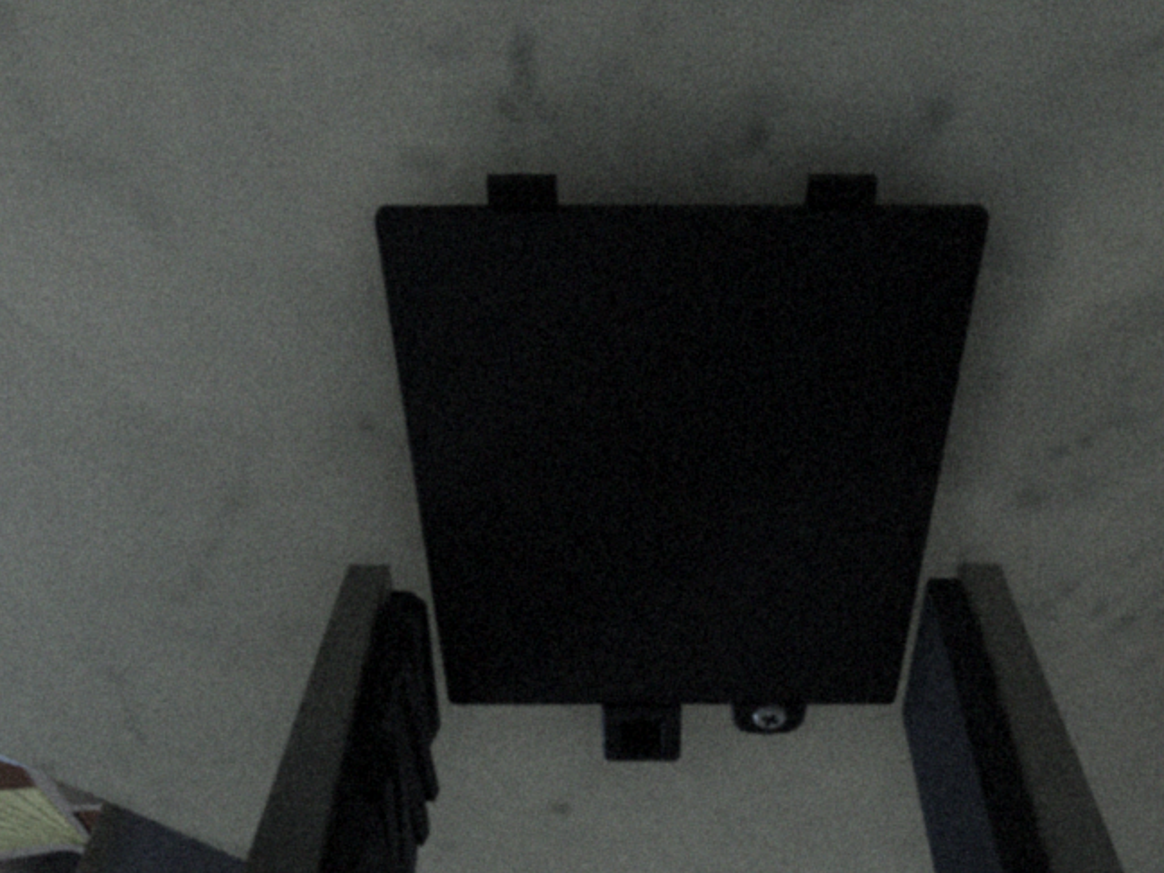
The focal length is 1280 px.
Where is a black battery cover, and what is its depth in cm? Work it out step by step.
Location: (766, 509)
Edge pixels: (413, 467), (941, 467)
Size in pixels = 941 - 413 = 528 px
Actual size ≈ 4.4 cm
Depth = focal length × actual size / size in pixels = 1280 × 4.4 / 528 = 10.7 cm
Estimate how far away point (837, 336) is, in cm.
9.9
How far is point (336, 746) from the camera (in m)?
0.10
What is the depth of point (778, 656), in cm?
12.3
